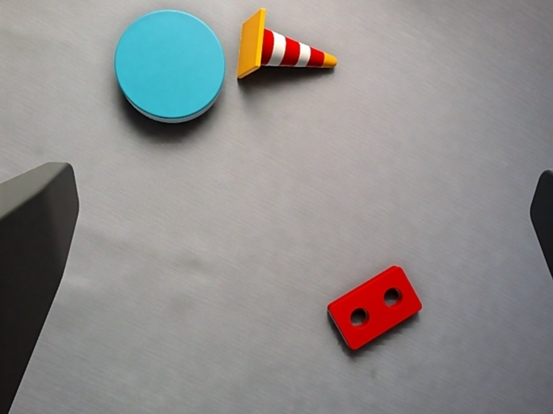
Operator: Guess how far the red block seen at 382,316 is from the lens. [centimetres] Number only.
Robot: 29.3
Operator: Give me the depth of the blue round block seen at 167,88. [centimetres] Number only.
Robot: 27.2
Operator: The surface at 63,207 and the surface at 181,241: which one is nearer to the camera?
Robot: surface at 63,207
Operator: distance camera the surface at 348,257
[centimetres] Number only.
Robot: 29.8
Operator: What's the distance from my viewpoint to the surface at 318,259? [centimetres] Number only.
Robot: 29.6
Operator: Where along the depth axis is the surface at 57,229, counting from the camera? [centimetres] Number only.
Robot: 9.8
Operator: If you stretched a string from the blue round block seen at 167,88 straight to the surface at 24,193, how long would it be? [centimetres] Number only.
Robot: 19.2
